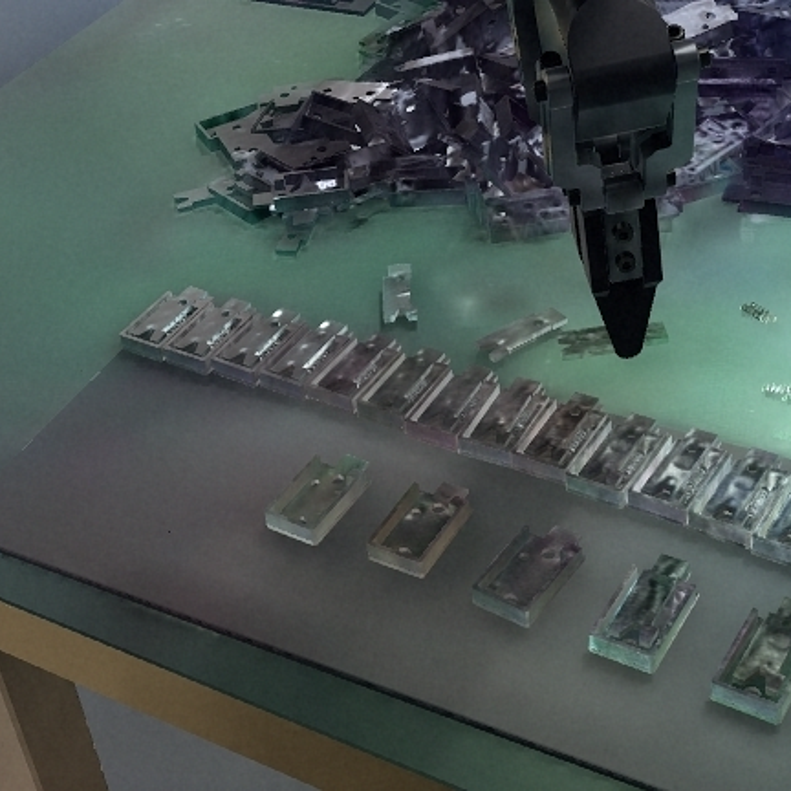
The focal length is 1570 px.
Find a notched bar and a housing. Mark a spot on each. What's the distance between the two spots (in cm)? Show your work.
Notched bar: at (585, 339), depth ~ 47.9 cm
Housing: at (498, 583), depth ~ 44.5 cm
Offset in the image plane ~ 7.7 cm
Depth offset = 47.9 - 44.5 = 3.4 cm
Straight-line distance = sqrt(offset in the image plane**2 + depth offset**2) = sqrt(7.7**2 + 3.4**2) = 8.4 cm
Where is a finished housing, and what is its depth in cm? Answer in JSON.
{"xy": [616, 447], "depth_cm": 47.5}
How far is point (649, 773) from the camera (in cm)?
39.2
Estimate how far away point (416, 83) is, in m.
0.649
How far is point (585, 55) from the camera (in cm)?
37.6
